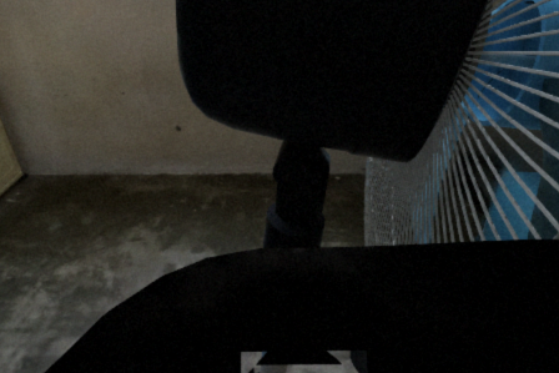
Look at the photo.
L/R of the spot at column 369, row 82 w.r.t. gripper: right
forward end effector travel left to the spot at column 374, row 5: 0.8 centimetres
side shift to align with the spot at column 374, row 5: right: 5.3 centimetres
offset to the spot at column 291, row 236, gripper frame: right: 2.9 centimetres, up: 3.3 centimetres and forward: 8.2 centimetres
